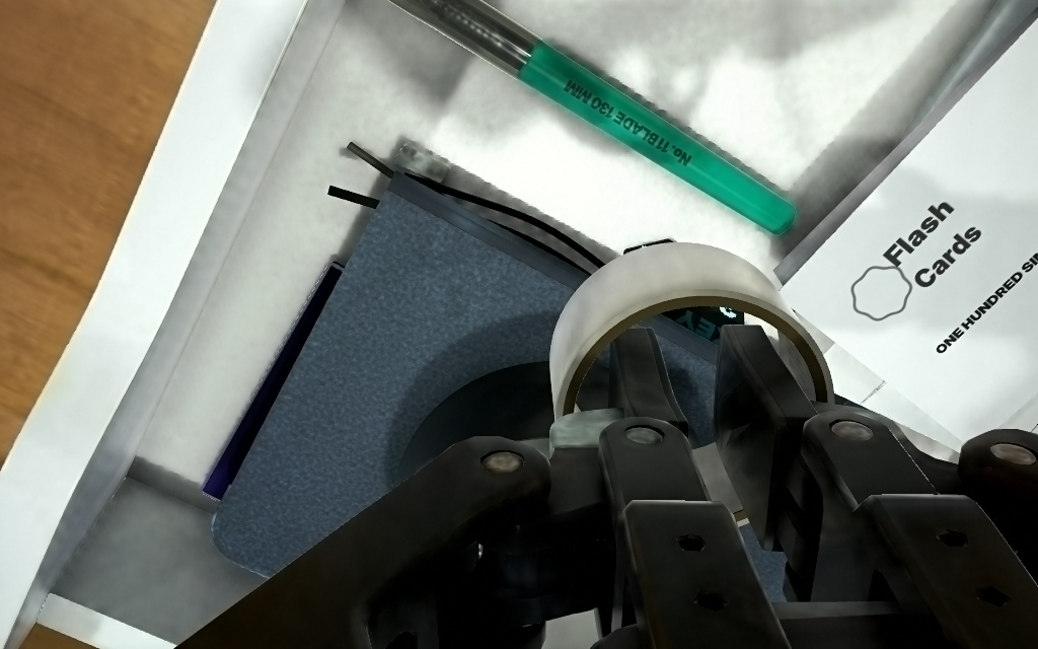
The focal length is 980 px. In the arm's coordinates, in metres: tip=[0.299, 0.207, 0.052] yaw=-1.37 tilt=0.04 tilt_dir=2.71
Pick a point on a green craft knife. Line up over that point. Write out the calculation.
Green craft knife: at (507, 55)
Going straight down, the gripper lands at: (615, 181)
Offset right in the image ≈ -0.031 m
Offset up in the image ≈ 0.037 m
Image right, in the arm's axes = (cos(yaw), sin(yaw)) = (cos(-1.37), sin(-1.37)) = (0.199, -0.980)
Image up, in the arm's axes = (-sin(yaw), cos(yaw)) = (0.980, 0.199)
Move = offset right × image right + offset up × image up = -0.031 × (0.199, -0.980) + 0.037 × (0.980, 0.199) = (0.030, 0.038) m
Target = tip + move = (0.299, 0.207) + (0.030, 0.038) = (0.329, 0.245) m
Length of the move = √(0.030² + 0.038²) = 0.048 m
Lined up to begin with (within 0.02 m)? 0.048 ≥ 0.02, so no
